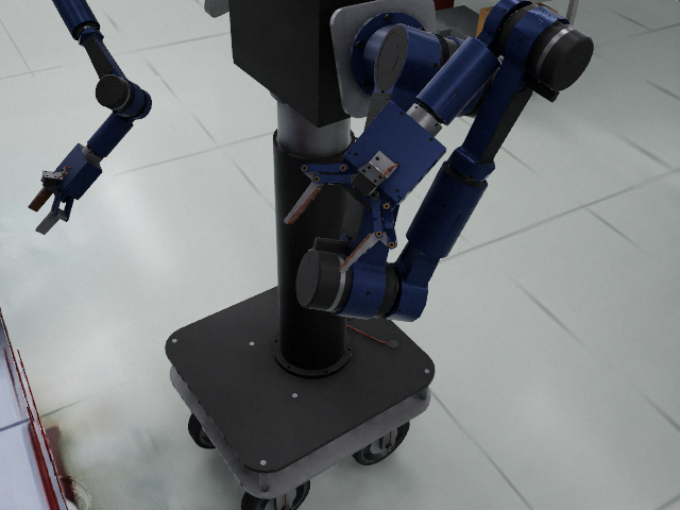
In the comparison between the point at (312, 103) and the point at (539, 422), the closer to the camera is the point at (312, 103).
The distance from the camera to the point at (87, 383) comes out to 2.2m.
The point at (210, 302) and the point at (643, 437) differ in depth, and the closer of them is the point at (643, 437).
From where the picture was taken, the point at (68, 173) is about 1.5m away.
From the viewpoint of this photo, the point at (165, 395) is 2.2m away.
From the point at (643, 437) to the point at (539, 422) it is 0.3m.
